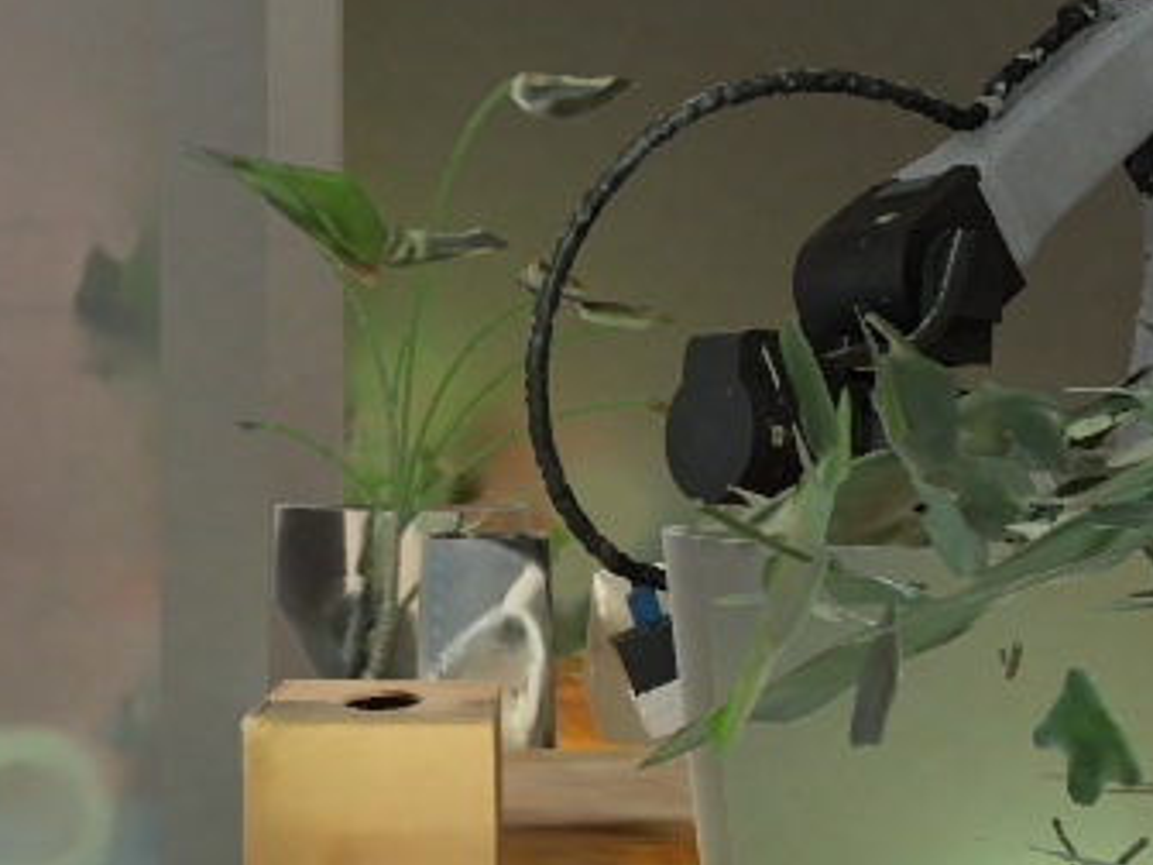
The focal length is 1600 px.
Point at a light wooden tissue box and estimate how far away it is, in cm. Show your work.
Location: (392, 822)
Edges: (244, 803), (500, 803)
Size in the image = 500 − 244 = 256 px
Actual size ≈ 11.4 cm
Distance from the camera = focal length × actual size / size in the image = 1600 × 11.4 / 256 = 71.2 cm
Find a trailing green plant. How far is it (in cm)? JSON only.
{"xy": [1134, 835], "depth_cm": 30.9}
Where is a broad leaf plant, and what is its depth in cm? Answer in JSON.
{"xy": [362, 574], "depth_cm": 126.4}
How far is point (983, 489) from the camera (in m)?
0.28
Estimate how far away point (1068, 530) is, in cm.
23.4
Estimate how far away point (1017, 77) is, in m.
0.73
